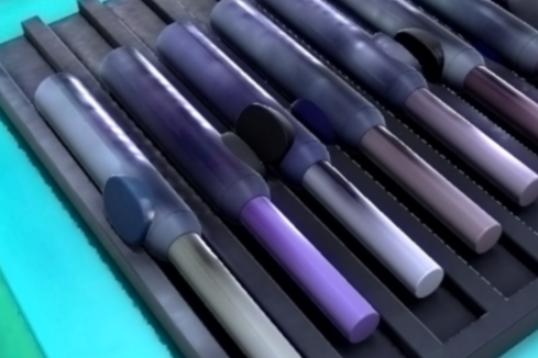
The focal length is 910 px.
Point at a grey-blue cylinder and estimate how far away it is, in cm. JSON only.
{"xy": [132, 197], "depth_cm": 40.9}
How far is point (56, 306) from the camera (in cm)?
41.7
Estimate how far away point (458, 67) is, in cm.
47.8
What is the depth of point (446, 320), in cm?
39.1
